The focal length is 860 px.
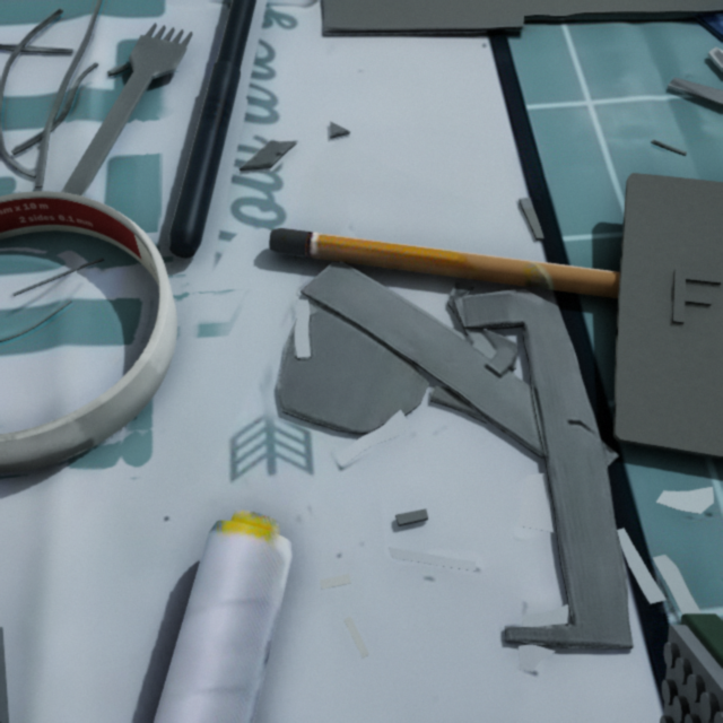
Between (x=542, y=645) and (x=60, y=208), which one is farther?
(x=60, y=208)

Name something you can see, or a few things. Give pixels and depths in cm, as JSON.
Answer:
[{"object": "white thread spool", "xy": [214, 646], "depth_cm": 19.3}, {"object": "small black hammer", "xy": [193, 227], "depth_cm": 26.8}, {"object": "flat grey scrap", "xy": [382, 380], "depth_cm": 24.8}, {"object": "orange pencil", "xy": [552, 279], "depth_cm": 26.0}]

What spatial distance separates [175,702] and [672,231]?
0.19 m

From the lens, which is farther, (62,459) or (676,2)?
(676,2)

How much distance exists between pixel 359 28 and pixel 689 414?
19.1 cm

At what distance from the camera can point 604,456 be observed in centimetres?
23.4

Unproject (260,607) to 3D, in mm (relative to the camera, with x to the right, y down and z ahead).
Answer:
(-24, 57, 200)

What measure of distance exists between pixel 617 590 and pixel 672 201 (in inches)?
4.89

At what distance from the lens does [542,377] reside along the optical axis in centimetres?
24.7

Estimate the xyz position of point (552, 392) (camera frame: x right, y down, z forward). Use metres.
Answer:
(0.055, 0.009, 0.244)

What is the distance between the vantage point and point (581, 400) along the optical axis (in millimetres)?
243

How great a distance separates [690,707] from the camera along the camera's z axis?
4.18 inches

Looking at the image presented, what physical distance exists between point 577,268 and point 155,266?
0.13 metres

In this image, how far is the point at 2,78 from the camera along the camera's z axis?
1.026ft

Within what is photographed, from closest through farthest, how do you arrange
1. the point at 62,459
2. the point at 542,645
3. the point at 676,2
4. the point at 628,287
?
the point at 542,645 → the point at 62,459 → the point at 628,287 → the point at 676,2

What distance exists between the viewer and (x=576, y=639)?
21.0 centimetres

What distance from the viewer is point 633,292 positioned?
25.5cm

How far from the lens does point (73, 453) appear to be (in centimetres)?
23.5
